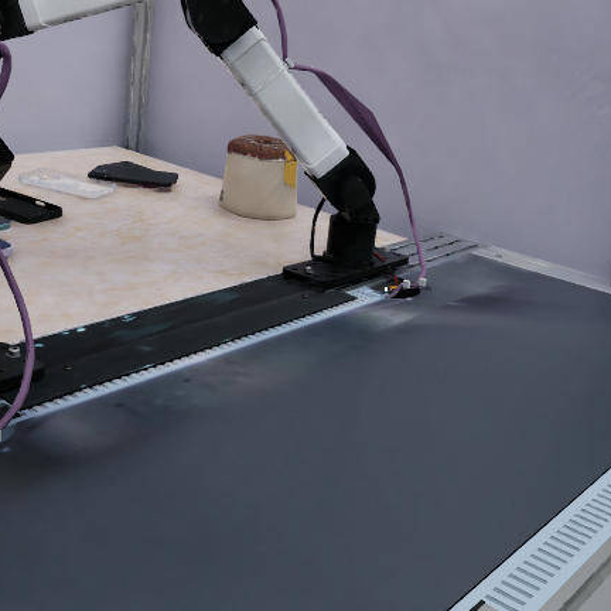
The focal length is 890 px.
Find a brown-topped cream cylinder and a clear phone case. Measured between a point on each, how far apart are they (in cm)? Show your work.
Brown-topped cream cylinder: pixel (255, 164), depth ≈ 137.0 cm
Clear phone case: pixel (74, 180), depth ≈ 149.3 cm
Gap across the image ≈ 30.1 cm
Depth gap = 149.3 - 137.0 = 12.3 cm
Total distance = √(gap across the image² + depth gap²) = √(30.1² + 12.3²) = 32.5 cm
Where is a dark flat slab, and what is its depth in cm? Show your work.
Position in the image: (99, 171)
Opposite edges: (89, 171), (176, 180)
Size in pixels = √((176 - 89)² + (180 - 171)²) = 87 px
Real size ≈ 14.9 cm
Distance = focal length × real size / size in pixels = 890 × 14.9 / 87 = 152.4 cm
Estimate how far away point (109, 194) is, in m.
1.451
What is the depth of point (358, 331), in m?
0.989
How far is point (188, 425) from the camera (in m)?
0.748
